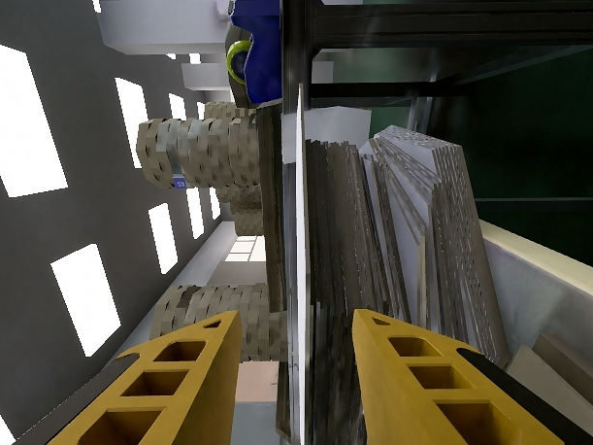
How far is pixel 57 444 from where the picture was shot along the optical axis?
3.7 cm

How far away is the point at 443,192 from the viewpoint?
0.175m

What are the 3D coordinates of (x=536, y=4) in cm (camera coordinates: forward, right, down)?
(44.3, 44.0, -40.0)

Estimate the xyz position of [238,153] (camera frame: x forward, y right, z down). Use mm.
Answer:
(1192, -296, -351)

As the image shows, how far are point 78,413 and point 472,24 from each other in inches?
27.07

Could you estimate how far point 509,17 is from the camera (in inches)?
17.71

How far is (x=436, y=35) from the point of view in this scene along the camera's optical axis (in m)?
0.458

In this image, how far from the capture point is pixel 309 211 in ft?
0.596

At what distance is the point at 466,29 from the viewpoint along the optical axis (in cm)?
45.6

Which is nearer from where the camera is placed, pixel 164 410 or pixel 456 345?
pixel 164 410

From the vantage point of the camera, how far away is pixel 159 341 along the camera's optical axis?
0.066m

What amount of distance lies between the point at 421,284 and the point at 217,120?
4.462 feet

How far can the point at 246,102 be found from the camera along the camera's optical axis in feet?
3.991

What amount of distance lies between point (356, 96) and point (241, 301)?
1.135 metres

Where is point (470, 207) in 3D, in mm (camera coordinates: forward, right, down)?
(172, 125, -11)

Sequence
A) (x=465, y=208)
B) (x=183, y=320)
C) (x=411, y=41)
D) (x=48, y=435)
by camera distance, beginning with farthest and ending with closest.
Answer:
(x=183, y=320) → (x=411, y=41) → (x=465, y=208) → (x=48, y=435)

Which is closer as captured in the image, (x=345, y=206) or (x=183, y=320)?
(x=345, y=206)

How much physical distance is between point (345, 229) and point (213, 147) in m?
1.188

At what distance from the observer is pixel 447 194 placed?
179mm

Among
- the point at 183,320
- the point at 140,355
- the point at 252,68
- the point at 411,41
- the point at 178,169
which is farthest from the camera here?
the point at 178,169

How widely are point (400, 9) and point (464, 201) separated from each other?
47.1 cm

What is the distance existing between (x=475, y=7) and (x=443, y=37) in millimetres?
66

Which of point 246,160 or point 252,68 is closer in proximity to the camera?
point 252,68
